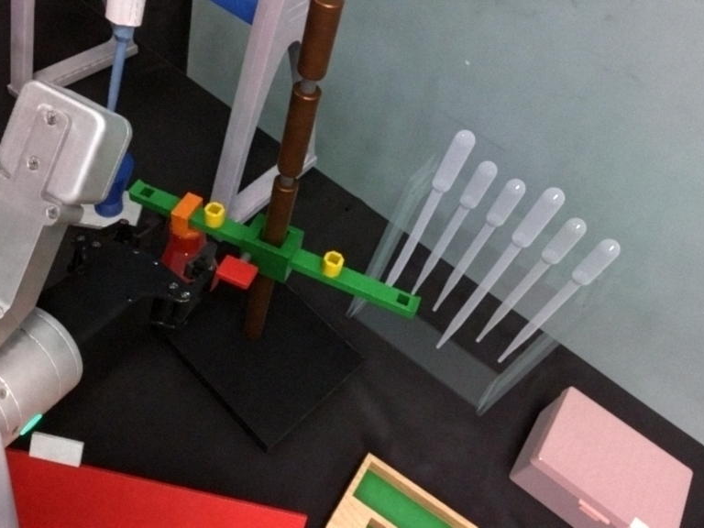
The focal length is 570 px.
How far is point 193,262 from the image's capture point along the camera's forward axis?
40.2 cm

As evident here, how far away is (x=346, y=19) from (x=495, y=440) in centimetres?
65.8

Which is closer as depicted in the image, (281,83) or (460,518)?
(460,518)

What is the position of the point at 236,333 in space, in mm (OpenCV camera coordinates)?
(-101, 61, 496)

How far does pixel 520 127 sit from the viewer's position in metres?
0.821

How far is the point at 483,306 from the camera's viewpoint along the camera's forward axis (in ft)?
1.995

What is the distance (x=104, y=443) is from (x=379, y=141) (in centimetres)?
69.5

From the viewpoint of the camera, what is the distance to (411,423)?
506mm

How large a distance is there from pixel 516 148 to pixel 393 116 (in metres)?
0.208

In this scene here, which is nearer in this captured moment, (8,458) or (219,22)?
(8,458)

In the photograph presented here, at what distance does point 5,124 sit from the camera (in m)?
0.593

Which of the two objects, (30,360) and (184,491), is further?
(184,491)

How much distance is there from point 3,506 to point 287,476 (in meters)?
0.268

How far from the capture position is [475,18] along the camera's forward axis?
765 millimetres

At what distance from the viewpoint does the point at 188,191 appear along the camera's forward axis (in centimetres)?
60.1

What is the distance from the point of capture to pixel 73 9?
73.9 cm

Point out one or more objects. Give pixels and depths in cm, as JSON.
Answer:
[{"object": "pink box", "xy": [563, 470], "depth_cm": 45.5}, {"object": "clear dropper stand", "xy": [455, 374], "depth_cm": 53.4}, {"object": "large translucent dropper", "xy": [533, 218], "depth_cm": 38.5}, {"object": "green block", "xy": [273, 260], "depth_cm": 39.6}, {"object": "small clear dropper", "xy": [477, 188], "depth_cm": 39.9}]

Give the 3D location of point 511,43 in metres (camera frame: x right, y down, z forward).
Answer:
(0.209, -0.289, 0.757)
